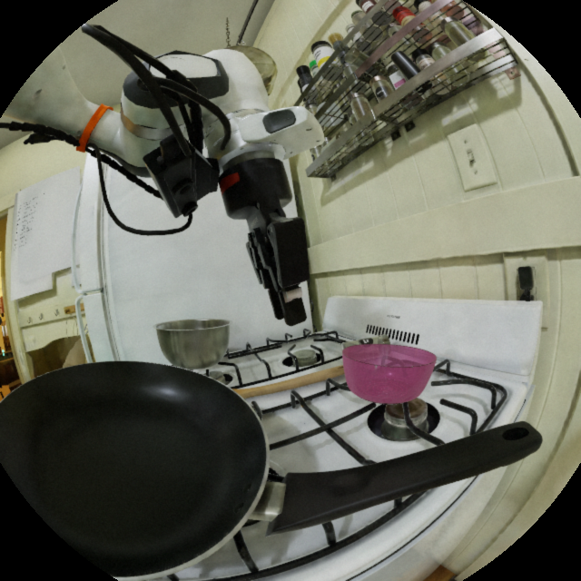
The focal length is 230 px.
For the log: distance between the steel bowl at column 210, row 341 and the fridge door at column 94, row 310, in centimetres? Roughly is fine. Digits only.
44
Tell me the distance between the point at column 484, row 446 and the point at column 526, row 307. (Unit: centimetres) Roughly is fine. Digits only.
26
From the camera, how far is the fridge door at column 94, row 310, in centimetres? Roughly is fine. Digits only.
51
Seen from the camera, which is farther off, the steel bowl at column 210, row 341 or the freezer door at column 90, row 237?
freezer door
Along the optical axis, what's the offset from the wooden spoon at column 242, row 392 to the point at column 127, row 219, in centimetres? Roughly is fine. Digits only.
21
distance from camera to the black frying pan at column 189, row 457, in centimetres? Roughly is fine. Digits only.
16
How far apart, point to point, are the freezer door at column 90, row 237 and the black frying pan at column 189, row 457, in centimetres? Roughly is fine. Digits only.
68
The pink bowl at column 371, row 373: less than 16 cm from camera?
no
